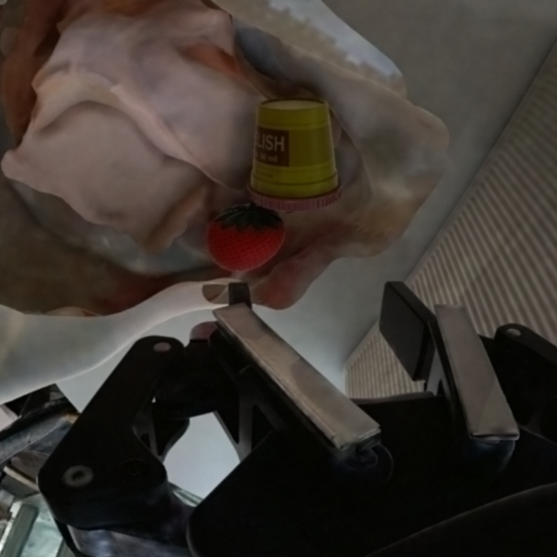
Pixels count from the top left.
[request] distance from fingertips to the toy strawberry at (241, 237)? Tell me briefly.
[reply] 79 millimeters, roughly.
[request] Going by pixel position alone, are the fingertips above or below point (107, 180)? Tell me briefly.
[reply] In the picture, the fingertips are below point (107, 180).
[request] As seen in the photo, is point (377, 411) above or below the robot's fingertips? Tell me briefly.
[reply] Point (377, 411) appears below the robot's fingertips in the photo.
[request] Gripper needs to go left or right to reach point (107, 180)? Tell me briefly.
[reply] From what I can see, left.
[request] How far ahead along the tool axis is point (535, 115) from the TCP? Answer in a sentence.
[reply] That'd be 87 millimeters.
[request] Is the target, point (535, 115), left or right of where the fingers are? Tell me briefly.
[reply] Right!
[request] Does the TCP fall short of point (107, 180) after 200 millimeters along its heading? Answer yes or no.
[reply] No
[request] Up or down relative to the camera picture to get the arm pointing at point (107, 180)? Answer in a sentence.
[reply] Go up.
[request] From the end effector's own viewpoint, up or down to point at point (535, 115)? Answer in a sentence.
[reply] It's up.
